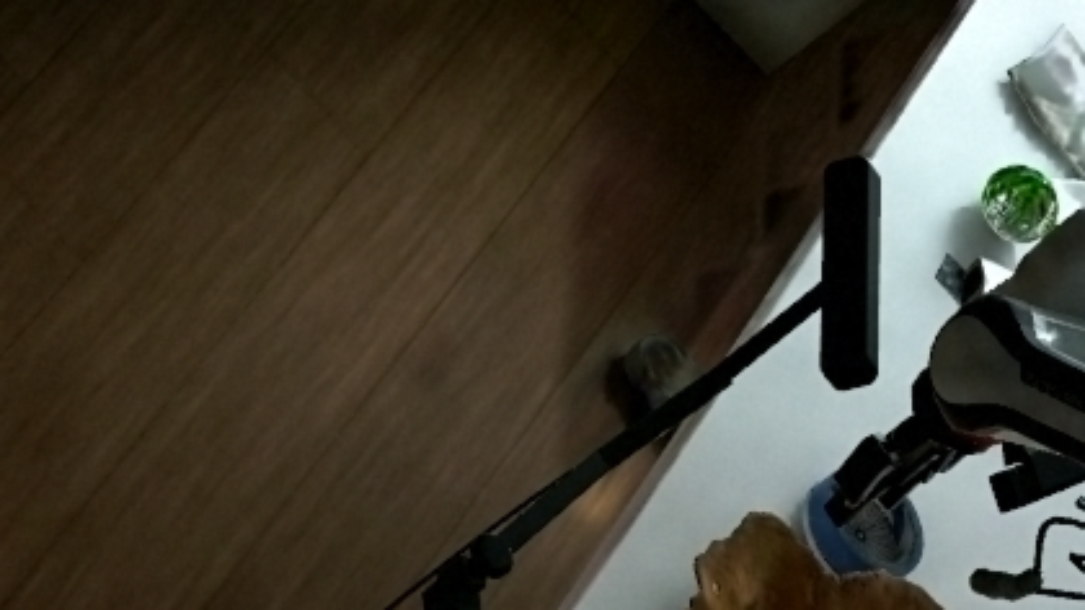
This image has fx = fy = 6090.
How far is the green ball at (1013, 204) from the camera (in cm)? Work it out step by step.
True span ≈ 6.2 cm
Edges: (981, 204), (1058, 204)
Apparent span = 1058 − 981 = 77 px
Depth = focal length × true span ÷ apparent span = 6090 × 6.2 ÷ 77 = 490.4 cm
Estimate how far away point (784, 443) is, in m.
4.617
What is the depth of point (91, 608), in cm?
509.6
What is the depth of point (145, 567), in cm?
516.0
